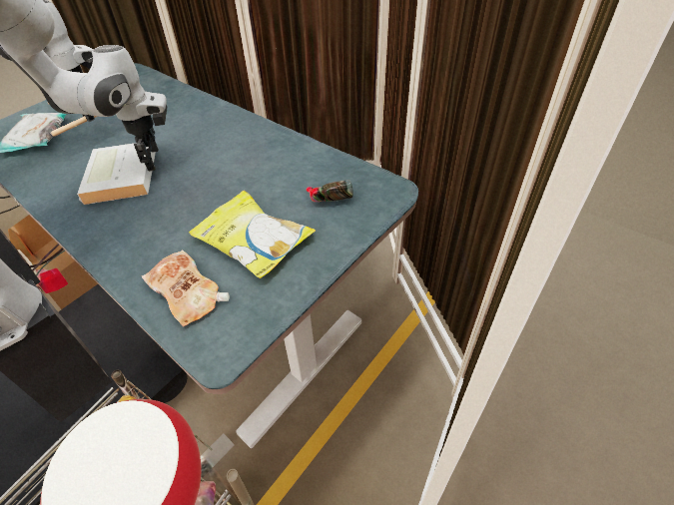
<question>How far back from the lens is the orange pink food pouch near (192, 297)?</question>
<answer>90.6 cm.</answer>
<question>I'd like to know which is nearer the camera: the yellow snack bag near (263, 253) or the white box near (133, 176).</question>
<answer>The yellow snack bag.</answer>
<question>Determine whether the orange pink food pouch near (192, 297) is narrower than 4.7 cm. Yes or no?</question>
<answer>No.</answer>
